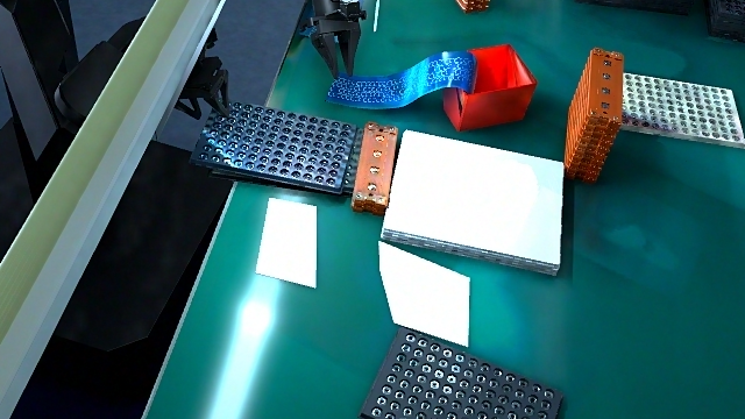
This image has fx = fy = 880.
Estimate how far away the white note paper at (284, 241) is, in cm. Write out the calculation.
Physical size ~ 9.0 cm
Edges: (261, 237), (316, 247)
Size in pixels = sqrt((316 - 261)**2 + (247 - 237)**2) = 56 px
Depth = focal length * physical size / size in pixels = 880 * 9.0 / 56 = 141.4 cm
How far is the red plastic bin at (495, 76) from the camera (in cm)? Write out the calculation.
Physical size ~ 17.1 cm
Edges: (443, 94), (534, 77)
Size in pixels = sqrt((534 - 443)**2 + (94 - 77)**2) = 93 px
Depth = focal length * physical size / size in pixels = 880 * 17.1 / 93 = 161.8 cm
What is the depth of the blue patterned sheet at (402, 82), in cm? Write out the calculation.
Physical size ~ 28.8 cm
Edges: (326, 97), (477, 69)
Size in pixels = sqrt((477 - 326)**2 + (97 - 69)**2) = 154 px
Depth = focal length * physical size / size in pixels = 880 * 28.8 / 154 = 164.6 cm
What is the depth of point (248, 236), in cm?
143.0
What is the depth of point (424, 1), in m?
1.916
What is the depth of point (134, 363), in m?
1.920
